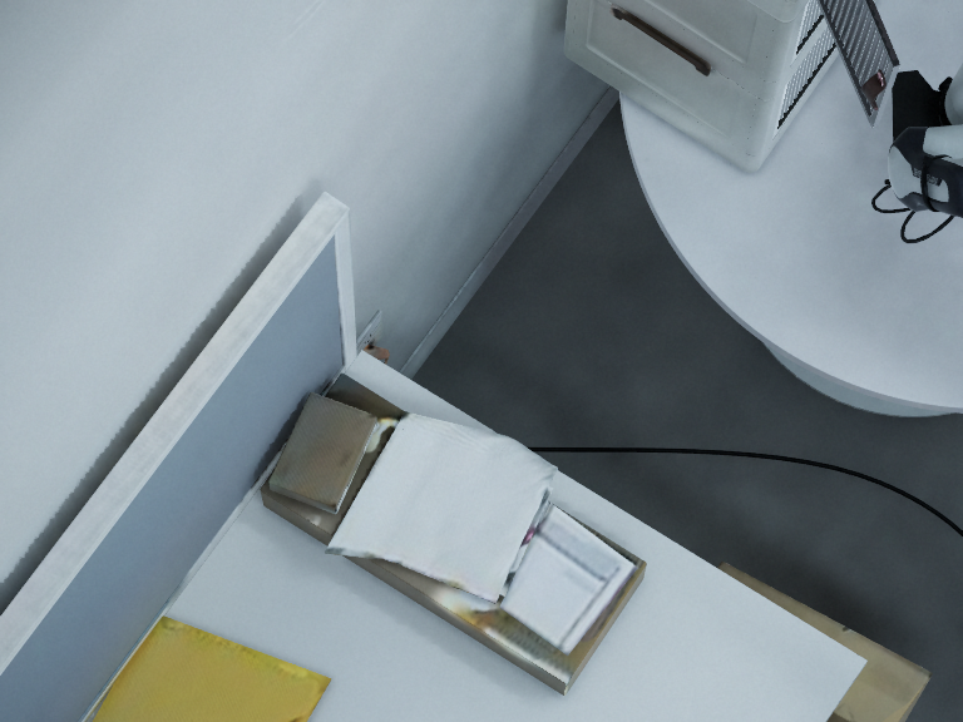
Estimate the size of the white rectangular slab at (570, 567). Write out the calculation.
Actual size ≈ 14.0 cm
Endpoints: (526, 626), (594, 535)
Size in pixels = √((594 - 526)² + (626 - 535)²) = 114 px
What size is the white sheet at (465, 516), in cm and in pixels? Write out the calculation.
Actual size ≈ 20.4 cm
Endpoints: (370, 473), (521, 542)
Size in pixels = √((521 - 370)² + (542 - 473)²) = 166 px
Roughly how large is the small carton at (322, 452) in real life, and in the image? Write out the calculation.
Actual size ≈ 12.9 cm
Endpoints: (300, 501), (345, 404)
Size in pixels = √((345 - 300)² + (501 - 404)²) = 107 px
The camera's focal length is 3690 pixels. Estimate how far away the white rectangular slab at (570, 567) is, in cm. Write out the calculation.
Depth = focal length · actual size / size in pixels = 3690 · 14.0 / 114 = 453.2 cm
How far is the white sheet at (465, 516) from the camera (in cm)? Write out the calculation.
Depth = focal length · actual size / size in pixels = 3690 · 20.4 / 166 = 453.5 cm
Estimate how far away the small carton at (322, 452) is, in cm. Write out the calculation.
Depth = focal length · actual size / size in pixels = 3690 · 12.9 / 107 = 444.9 cm
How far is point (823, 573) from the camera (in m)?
5.350
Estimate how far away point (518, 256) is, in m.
5.480
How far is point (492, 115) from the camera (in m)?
4.831
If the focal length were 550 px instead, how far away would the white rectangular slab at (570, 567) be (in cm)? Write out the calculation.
Depth = focal length · actual size / size in pixels = 550 · 14.0 / 114 = 67.5 cm
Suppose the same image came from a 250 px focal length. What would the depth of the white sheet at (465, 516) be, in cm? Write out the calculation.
Depth = focal length · actual size / size in pixels = 250 · 20.4 / 166 = 30.7 cm
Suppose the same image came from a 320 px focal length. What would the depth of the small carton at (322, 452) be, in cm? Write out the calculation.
Depth = focal length · actual size / size in pixels = 320 · 12.9 / 107 = 38.6 cm
